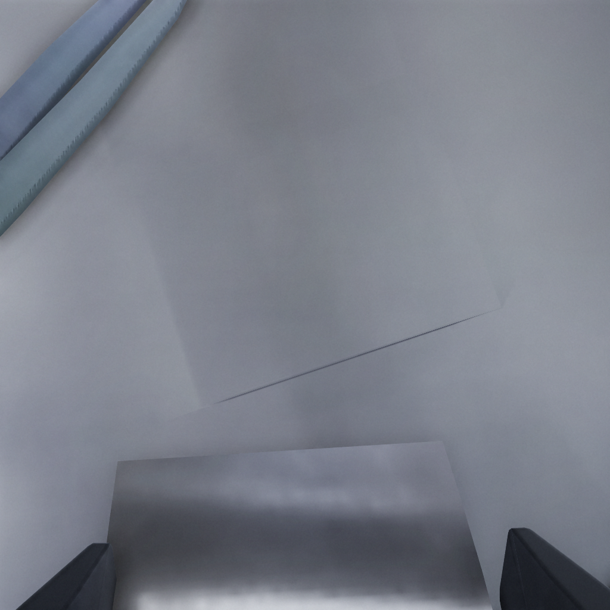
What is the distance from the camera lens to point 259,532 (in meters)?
0.117

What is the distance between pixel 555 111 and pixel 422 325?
6.1 cm

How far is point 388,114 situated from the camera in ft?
0.577

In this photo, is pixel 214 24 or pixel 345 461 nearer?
pixel 345 461

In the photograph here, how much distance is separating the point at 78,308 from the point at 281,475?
72mm

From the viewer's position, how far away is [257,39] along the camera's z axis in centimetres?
17.7

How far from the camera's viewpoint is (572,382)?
0.170m

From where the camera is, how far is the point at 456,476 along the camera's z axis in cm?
16.7

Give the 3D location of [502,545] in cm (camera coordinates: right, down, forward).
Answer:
(4.4, 5.4, 16.5)

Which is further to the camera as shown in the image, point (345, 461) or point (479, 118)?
point (479, 118)

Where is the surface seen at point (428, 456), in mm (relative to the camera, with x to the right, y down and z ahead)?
(21, 26, 125)

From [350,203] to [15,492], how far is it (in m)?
0.101

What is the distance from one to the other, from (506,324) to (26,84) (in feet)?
0.403

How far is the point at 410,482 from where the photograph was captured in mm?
122

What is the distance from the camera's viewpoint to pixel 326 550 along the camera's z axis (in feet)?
0.377

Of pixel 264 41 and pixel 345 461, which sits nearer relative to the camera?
pixel 345 461

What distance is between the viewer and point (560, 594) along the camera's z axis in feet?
0.288
